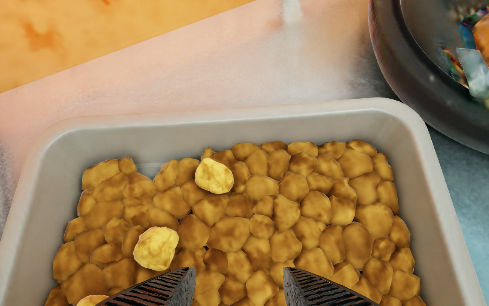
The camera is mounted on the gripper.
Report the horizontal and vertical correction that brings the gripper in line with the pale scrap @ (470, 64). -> right: 17.0cm / up: 11.1cm
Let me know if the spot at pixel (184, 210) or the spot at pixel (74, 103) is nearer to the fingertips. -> the spot at pixel (184, 210)
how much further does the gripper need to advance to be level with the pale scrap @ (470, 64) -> 9.8cm
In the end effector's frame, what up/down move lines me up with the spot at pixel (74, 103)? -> up: 8.3cm
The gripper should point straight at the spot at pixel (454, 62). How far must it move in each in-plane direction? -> right: 18.9cm / up: 11.9cm
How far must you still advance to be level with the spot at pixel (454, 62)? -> 14.7cm
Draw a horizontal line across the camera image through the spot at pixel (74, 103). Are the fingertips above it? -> no
